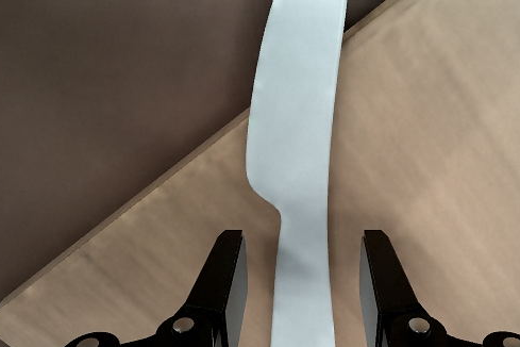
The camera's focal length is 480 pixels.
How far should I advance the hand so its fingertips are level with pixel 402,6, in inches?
0.5 in
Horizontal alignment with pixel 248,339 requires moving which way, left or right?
Left
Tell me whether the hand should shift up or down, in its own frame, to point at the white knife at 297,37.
Up
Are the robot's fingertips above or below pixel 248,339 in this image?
Above
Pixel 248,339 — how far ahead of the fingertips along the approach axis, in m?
0.011 m
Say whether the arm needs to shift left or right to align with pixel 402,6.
Right
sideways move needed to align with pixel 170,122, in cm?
Left by 4.4 cm
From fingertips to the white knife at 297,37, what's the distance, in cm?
6.6 cm
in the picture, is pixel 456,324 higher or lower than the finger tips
Lower
